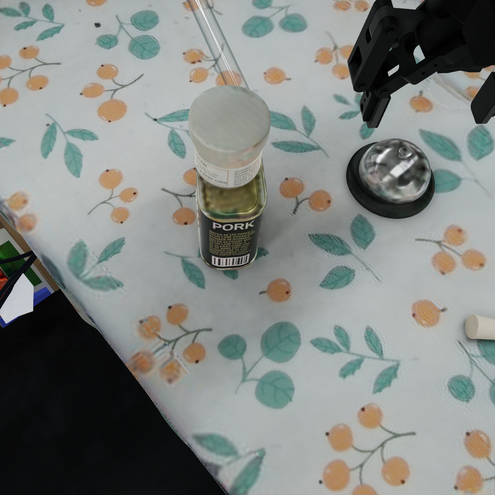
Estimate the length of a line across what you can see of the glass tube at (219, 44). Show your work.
Real size ~ 2.0 cm
Endpoints: (209, 49), (226, 41)
Size in pixels = sqrt((226 - 209)**2 + (49 - 41)**2) = 19 px
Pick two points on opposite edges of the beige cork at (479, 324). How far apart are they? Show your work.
Real size ~ 1.9 cm
Endpoints: (479, 339), (480, 316)
Size in pixels = sqrt((480 - 479)**2 + (339 - 316)**2) = 23 px
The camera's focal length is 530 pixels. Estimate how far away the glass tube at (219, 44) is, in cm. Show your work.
Depth = focal length * real size / size in pixels = 530 * 2.0 / 19 = 55.8 cm
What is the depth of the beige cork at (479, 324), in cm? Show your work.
Depth = focal length * real size / size in pixels = 530 * 1.9 / 23 = 43.8 cm
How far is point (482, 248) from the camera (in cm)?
48.4
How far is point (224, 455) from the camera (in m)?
0.40
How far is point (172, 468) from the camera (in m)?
0.90
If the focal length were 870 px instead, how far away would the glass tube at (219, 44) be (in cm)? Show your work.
Depth = focal length * real size / size in pixels = 870 * 2.0 / 19 = 91.6 cm
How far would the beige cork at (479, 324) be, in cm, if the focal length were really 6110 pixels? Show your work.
Depth = focal length * real size / size in pixels = 6110 * 1.9 / 23 = 504.7 cm
